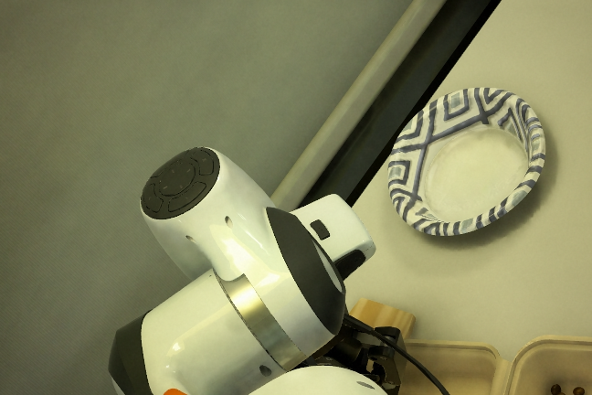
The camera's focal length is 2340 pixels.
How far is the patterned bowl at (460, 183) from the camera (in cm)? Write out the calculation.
Actual size ≈ 14.8 cm
Edge pixels: (391, 197), (539, 123)
Size in the image = √((539 − 391)² + (197 − 123)²) = 165 px
Distance from the camera = focal length × actual size / size in the image = 2340 × 14.8 / 165 = 209.9 cm
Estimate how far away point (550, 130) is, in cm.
209.8
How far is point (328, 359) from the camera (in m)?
1.924
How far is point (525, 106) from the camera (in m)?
2.077
